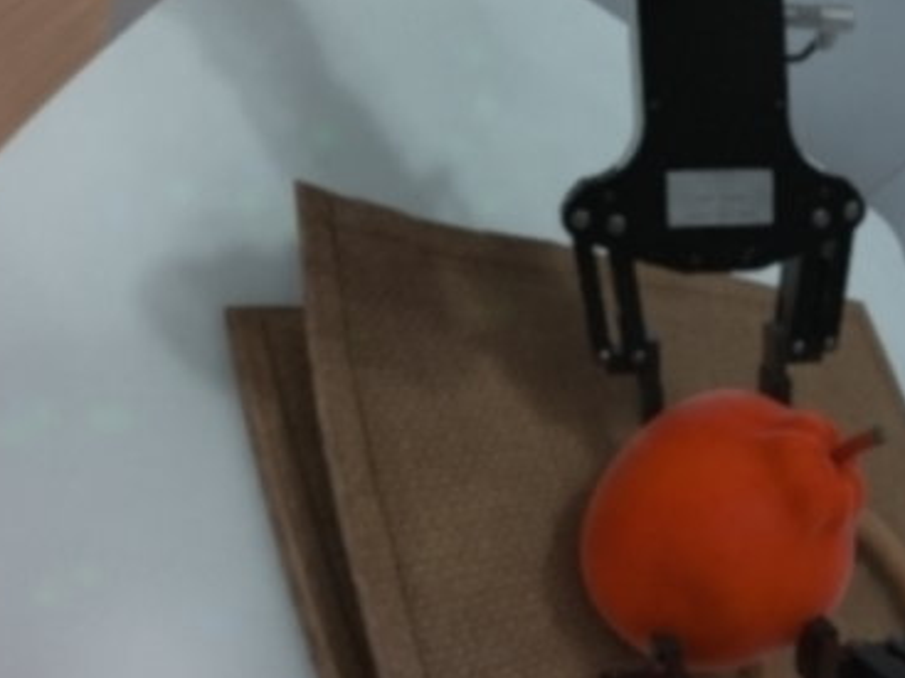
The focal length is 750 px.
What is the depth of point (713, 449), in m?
0.185
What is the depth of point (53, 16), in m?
1.118
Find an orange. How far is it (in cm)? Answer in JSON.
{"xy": [745, 518], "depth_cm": 17.5}
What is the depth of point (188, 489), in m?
0.196
